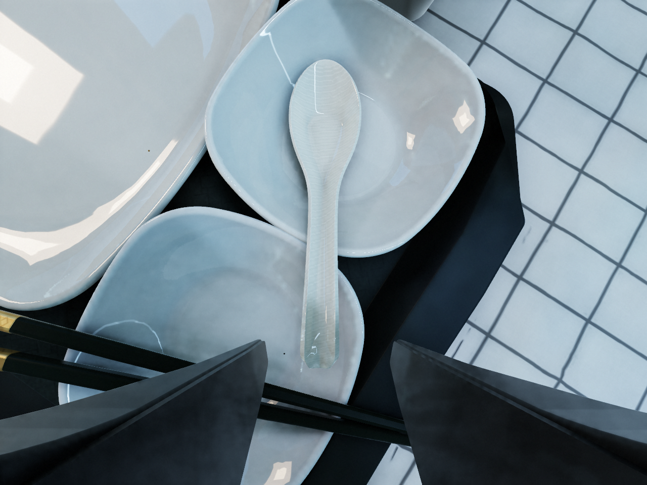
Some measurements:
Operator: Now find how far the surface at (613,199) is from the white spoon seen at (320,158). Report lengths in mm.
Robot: 185 millimetres
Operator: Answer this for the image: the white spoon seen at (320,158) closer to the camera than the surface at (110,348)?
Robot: no
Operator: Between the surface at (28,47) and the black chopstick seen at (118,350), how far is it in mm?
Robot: 184 millimetres
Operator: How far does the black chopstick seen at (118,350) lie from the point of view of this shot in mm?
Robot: 123 millimetres
